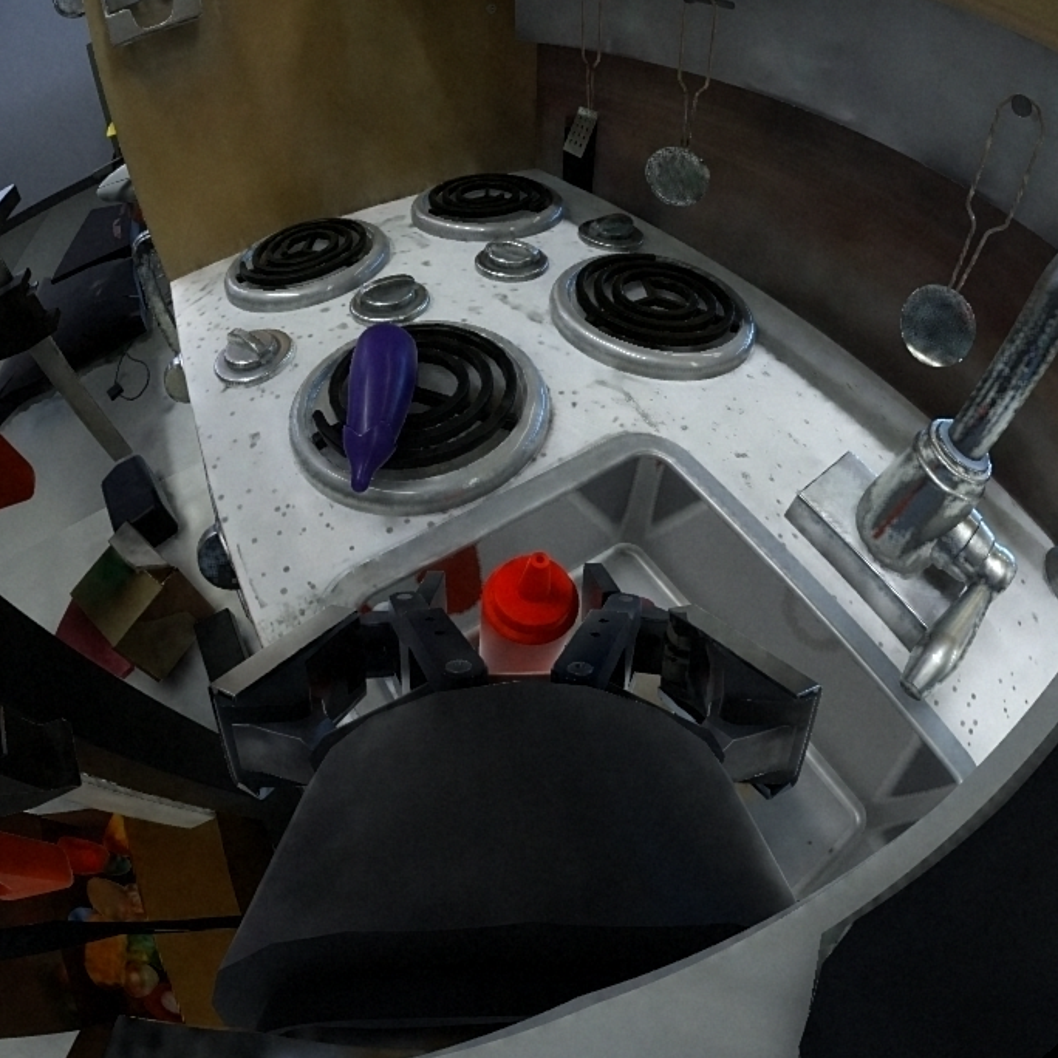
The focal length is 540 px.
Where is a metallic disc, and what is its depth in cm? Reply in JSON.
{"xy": [935, 308], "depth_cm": 19.9}
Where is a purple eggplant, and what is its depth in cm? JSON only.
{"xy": [396, 358], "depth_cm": 22.9}
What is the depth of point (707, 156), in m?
0.33
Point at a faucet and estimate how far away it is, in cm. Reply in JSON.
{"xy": [1043, 341], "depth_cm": 10.6}
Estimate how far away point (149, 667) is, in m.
0.68
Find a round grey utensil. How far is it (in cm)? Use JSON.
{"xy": [668, 184], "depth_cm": 31.0}
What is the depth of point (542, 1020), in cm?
1.5
